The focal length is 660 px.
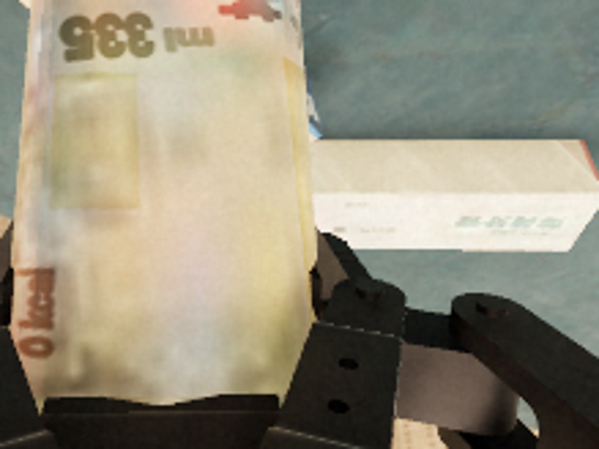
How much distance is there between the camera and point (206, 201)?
117 millimetres

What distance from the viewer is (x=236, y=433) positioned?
83 mm

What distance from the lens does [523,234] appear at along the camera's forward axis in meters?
0.423

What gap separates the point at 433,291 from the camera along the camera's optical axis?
1.857 feet

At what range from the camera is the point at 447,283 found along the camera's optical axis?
55.6 centimetres

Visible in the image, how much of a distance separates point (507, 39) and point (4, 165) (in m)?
0.303

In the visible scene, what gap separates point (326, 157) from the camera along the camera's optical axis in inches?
15.40

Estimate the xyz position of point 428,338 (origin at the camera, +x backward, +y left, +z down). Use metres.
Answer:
(-0.116, -0.020, 0.018)

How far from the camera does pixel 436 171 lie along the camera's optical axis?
0.393 meters

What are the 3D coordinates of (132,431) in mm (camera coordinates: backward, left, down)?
(-81, 21, 25)

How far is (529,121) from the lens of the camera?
400 millimetres
